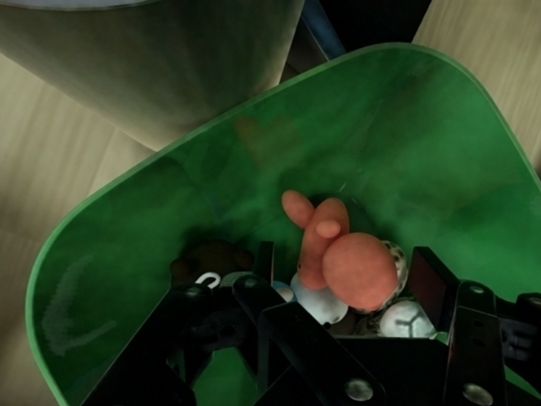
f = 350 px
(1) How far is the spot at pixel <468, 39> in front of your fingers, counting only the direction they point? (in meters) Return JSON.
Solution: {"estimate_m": 0.095}
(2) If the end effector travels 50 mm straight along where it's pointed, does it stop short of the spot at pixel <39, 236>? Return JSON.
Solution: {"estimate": false}
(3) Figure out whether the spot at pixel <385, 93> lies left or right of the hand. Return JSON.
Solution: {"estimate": "right"}
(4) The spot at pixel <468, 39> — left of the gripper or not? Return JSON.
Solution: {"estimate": false}
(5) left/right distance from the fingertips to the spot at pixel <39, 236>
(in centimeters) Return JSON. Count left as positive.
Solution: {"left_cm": 16.3}
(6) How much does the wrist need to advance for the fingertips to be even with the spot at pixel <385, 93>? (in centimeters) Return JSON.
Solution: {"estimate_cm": 1.0}
